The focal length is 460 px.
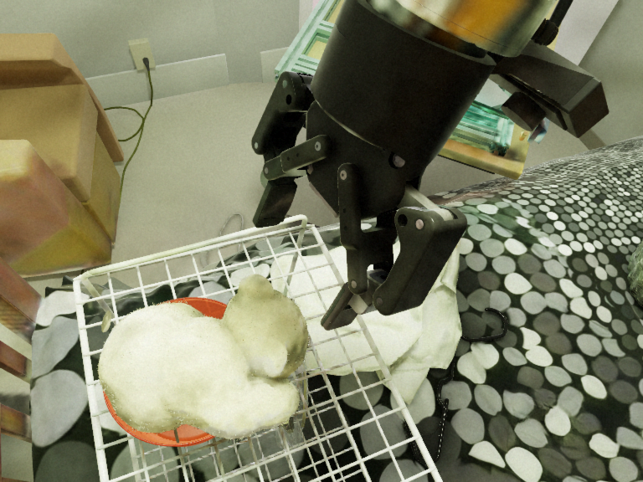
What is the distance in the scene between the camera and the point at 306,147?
253mm

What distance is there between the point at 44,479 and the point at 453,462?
0.594 m

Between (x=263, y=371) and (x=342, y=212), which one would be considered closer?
(x=342, y=212)

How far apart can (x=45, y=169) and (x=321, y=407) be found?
1.076 meters

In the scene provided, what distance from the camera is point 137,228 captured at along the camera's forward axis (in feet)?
5.913

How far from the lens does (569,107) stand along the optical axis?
221mm

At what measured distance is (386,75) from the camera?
188 millimetres

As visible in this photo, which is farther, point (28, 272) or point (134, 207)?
point (134, 207)

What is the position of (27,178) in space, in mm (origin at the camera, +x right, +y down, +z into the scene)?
(-767, -163, 1191)

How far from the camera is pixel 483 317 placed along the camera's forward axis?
83.4 cm

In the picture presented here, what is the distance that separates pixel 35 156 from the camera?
1.247m

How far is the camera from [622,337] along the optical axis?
830mm

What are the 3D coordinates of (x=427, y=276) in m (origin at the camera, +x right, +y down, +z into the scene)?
(0.052, 0.017, 0.223)

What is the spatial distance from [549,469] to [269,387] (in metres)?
0.611

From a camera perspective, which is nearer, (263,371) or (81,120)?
(263,371)

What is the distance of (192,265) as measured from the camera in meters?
1.729

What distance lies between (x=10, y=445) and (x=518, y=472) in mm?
1427
